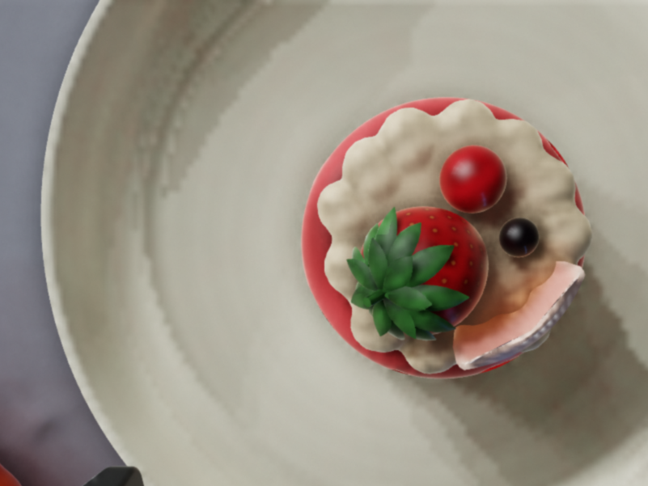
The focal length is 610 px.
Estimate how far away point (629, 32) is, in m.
0.162
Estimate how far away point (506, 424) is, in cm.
18.1
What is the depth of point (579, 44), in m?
0.164
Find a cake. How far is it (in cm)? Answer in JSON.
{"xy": [409, 265], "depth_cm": 10.4}
